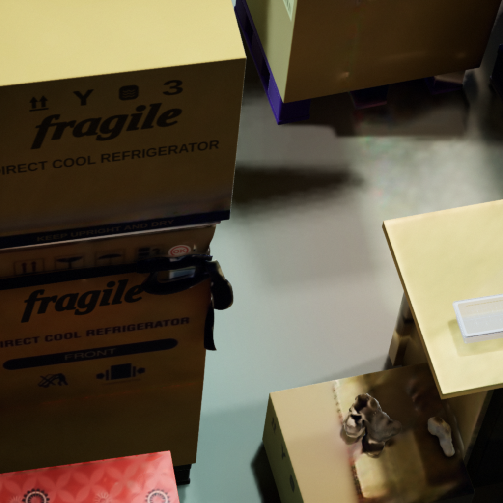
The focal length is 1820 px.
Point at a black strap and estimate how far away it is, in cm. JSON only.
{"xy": [221, 289], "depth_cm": 460.4}
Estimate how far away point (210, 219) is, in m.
4.369
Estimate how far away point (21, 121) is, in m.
3.908
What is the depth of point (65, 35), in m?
3.884
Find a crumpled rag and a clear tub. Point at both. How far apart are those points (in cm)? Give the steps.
Crumpled rag: pixel (378, 433), depth ~ 533.6 cm
Clear tub: pixel (487, 313), depth ~ 504.3 cm
Gap in the image plane ~ 45.6 cm
Depth gap = 533.6 - 504.3 = 29.3 cm
Straight-line distance = sqrt(gap in the image plane**2 + depth gap**2) = sqrt(45.6**2 + 29.3**2) = 54.2 cm
